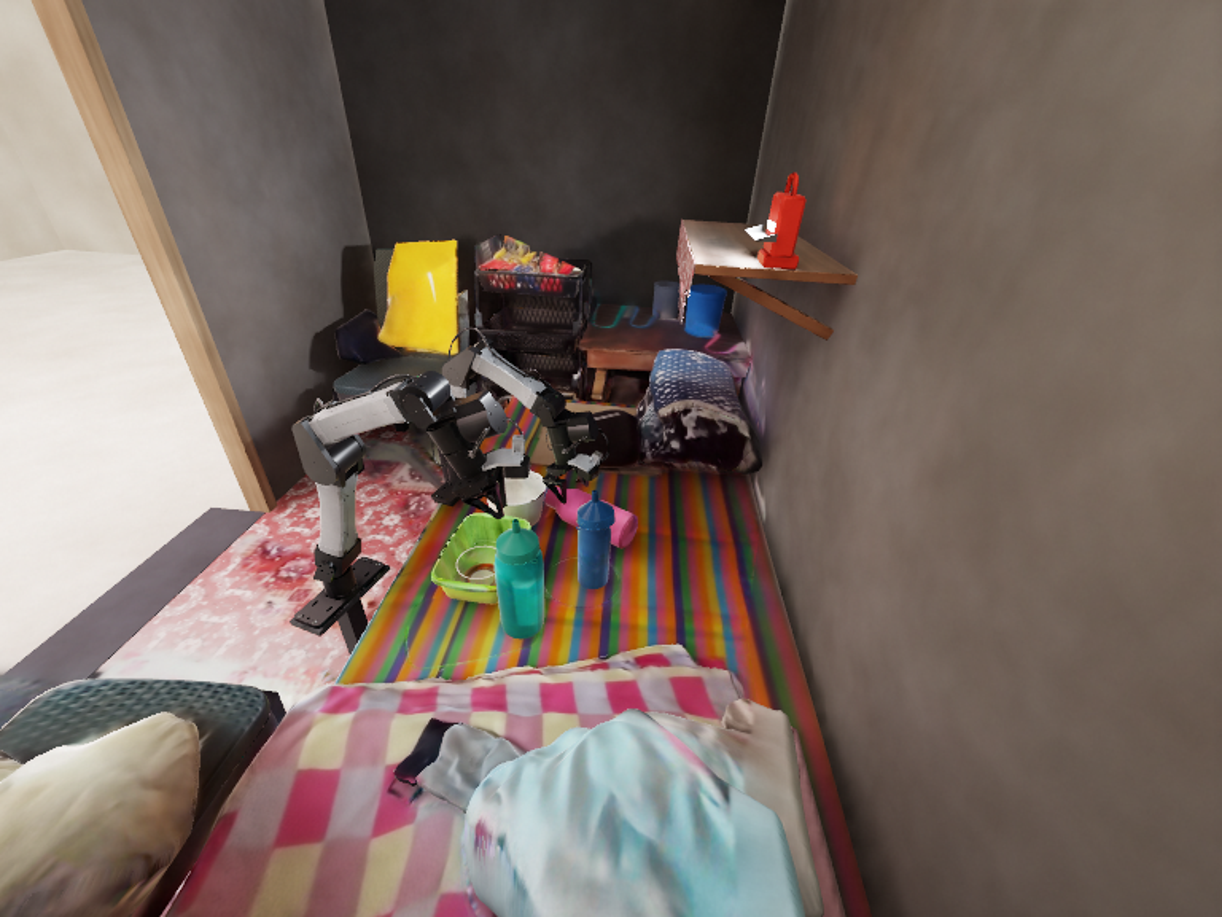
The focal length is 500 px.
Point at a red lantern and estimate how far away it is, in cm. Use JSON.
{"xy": [777, 250], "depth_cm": 98.3}
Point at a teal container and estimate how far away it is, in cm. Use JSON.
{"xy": [517, 581], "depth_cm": 95.7}
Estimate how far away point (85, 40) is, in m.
1.147
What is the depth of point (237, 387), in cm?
169.3
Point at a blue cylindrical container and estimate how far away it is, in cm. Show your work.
Position in the image: (702, 304)
Edge pixels: (698, 335), (709, 285)
Apparent span = sqrt((709 - 698)**2 + (335 - 285)**2) = 51 px
True span ~ 20.3 cm
Depth = focal length * true span / apparent span = 500 * 20.3 / 51 = 199.0 cm
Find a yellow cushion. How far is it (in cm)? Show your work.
Position in the image: (414, 277)
Edge pixels: (418, 241), (418, 348)
Apparent span = 348 - 241 = 107 px
True span ~ 40.8 cm
Depth = focal length * true span / apparent span = 500 * 40.8 / 107 = 190.7 cm
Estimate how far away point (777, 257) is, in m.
0.994
